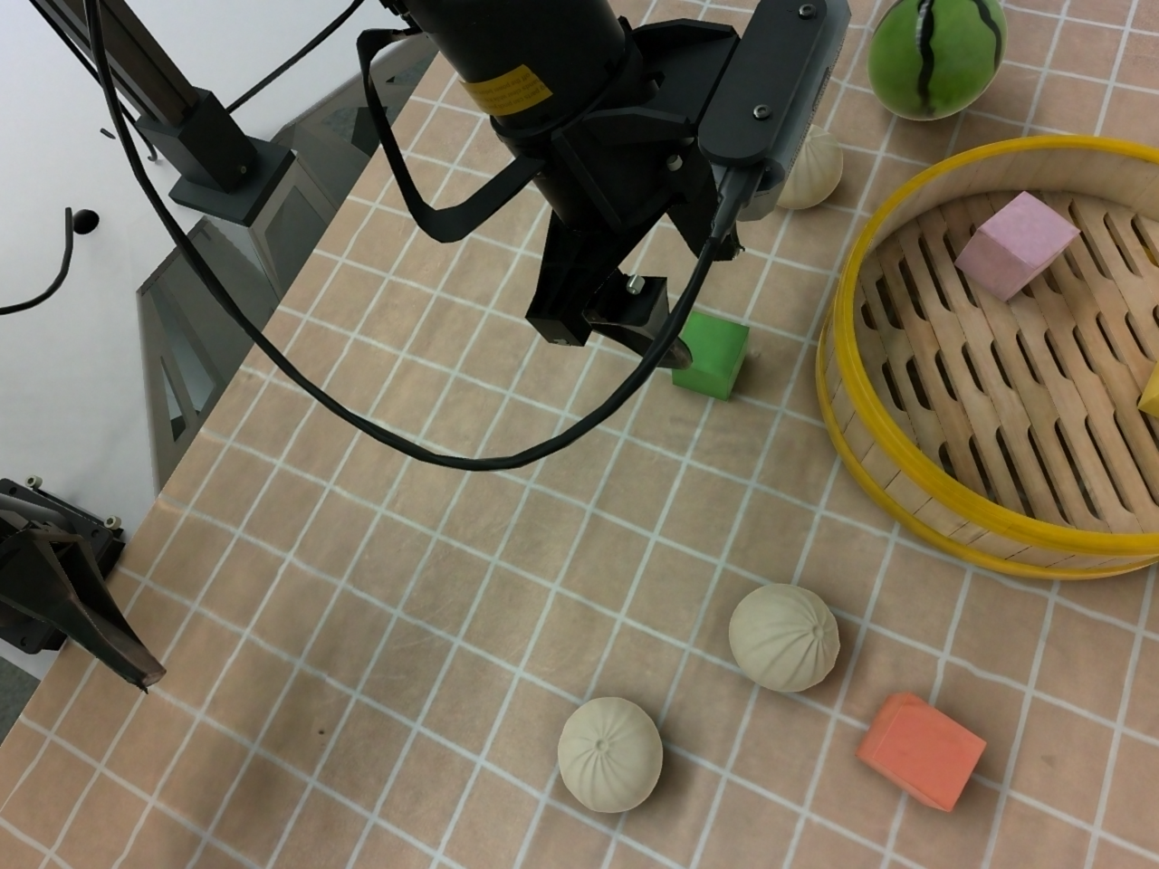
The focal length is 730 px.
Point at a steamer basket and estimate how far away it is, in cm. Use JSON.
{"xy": [864, 415], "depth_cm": 35.3}
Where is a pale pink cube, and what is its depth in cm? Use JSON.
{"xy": [1025, 249], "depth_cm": 36.7}
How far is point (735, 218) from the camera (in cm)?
22.4
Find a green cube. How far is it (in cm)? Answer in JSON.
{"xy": [727, 338], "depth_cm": 40.5}
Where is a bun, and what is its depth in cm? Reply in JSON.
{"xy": [781, 625], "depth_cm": 34.2}
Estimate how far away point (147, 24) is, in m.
0.652
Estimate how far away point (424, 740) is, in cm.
38.6
